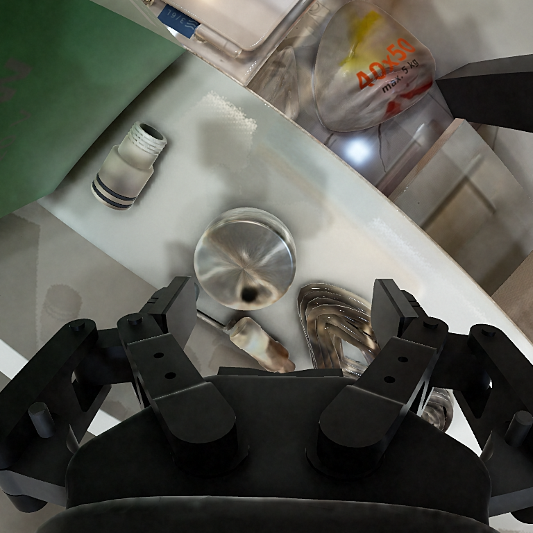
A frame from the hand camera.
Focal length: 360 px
Hey, how wide's the round metal cap? Give it in inches. Answer: 2.2 in
What's the depth to the small cylinder at pixel (x=272, y=349)? Give it in inches. Answer: 8.6 in
Distance of the round metal cap from the lens? Give it in inches. Answer: 7.5 in
